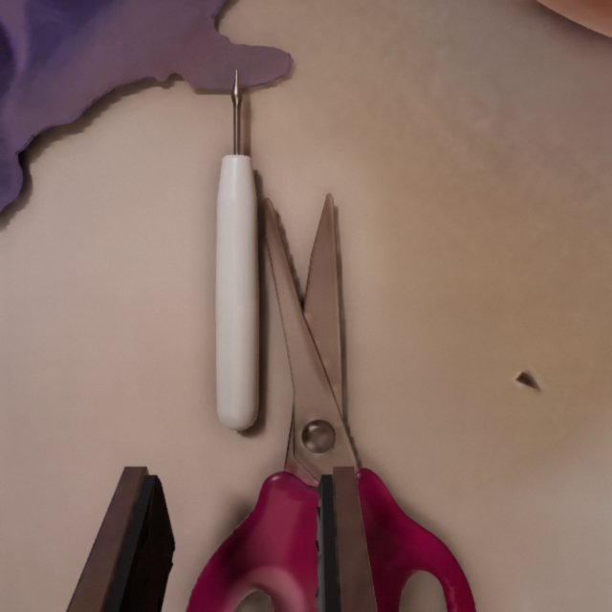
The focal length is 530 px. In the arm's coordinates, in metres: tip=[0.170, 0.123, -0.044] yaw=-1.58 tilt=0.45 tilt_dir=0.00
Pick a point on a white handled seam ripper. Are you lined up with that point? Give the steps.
White handled seam ripper: at (229, 353)
Going straight down, the gripper lands at: (262, 425)
Error right in the image ≈ -0.007 m
Error up in the image ≈ 0.023 m
Image right, in the arm's axes = (cos(yaw), sin(yaw)) = (cos(-1.58), sin(-1.58)) = (-0.009, -1.000)
Image up, in the arm's axes = (-sin(yaw), cos(yaw)) = (1.000, -0.009)
Move = error right * image right + error up * image up = -0.007 * (-0.009, -1.000) + 0.023 * (1.000, -0.009) = (0.023, 0.007) m
New position = tip + move = (0.170, 0.123) + (0.023, 0.007) = (0.193, 0.130) m
Distance to move = sqrt(0.023^2 + 0.007^2) = 0.024 m
Lined up (within 0.02 m)? 0.024 >= 0.02, so no
